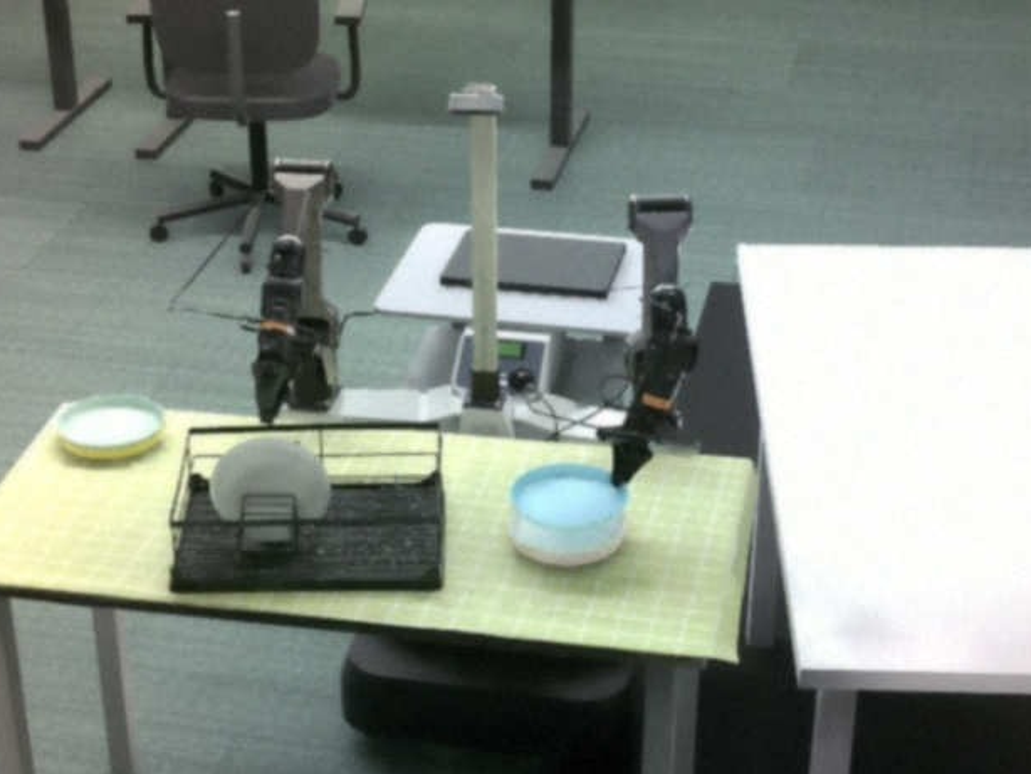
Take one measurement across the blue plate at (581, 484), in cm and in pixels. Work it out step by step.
Actual span ≈ 18.3 cm
Opposite edges: (510, 497), (629, 497)
Apparent span = 629 - 510 = 119 px
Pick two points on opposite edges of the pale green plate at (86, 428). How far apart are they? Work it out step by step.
Actual span ≈ 18.5 cm
Opposite edges: (56, 428), (166, 417)
Apparent span = √((166 - 56)² + (428 - 417)²) = 111 px
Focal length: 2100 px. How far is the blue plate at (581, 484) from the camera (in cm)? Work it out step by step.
Depth = focal length × actual span / apparent span = 2100 × 18.3 / 119 = 322.9 cm
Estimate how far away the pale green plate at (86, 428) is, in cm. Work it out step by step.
Depth = focal length × actual span / apparent span = 2100 × 18.5 / 111 = 350.0 cm
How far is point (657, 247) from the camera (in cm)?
324.0
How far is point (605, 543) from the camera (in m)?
3.221
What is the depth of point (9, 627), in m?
3.297
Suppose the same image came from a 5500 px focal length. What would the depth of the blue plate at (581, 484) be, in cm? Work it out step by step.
Depth = focal length × actual span / apparent span = 5500 × 18.3 / 119 = 845.8 cm
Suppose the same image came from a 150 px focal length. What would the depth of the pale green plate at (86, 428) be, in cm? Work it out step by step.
Depth = focal length × actual span / apparent span = 150 × 18.5 / 111 = 25.0 cm
